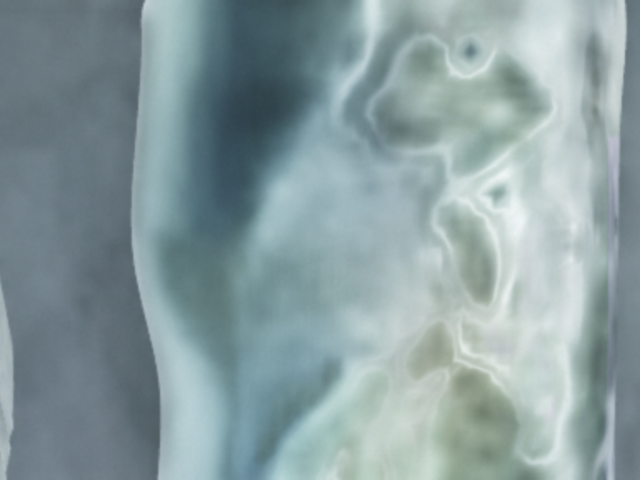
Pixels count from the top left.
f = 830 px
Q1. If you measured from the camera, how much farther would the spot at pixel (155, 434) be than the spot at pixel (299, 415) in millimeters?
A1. 72 millimetres

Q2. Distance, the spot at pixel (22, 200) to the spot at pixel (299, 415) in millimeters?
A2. 98 millimetres

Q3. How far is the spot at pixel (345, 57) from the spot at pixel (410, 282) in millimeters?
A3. 26 millimetres

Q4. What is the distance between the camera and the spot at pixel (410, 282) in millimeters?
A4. 94 millimetres

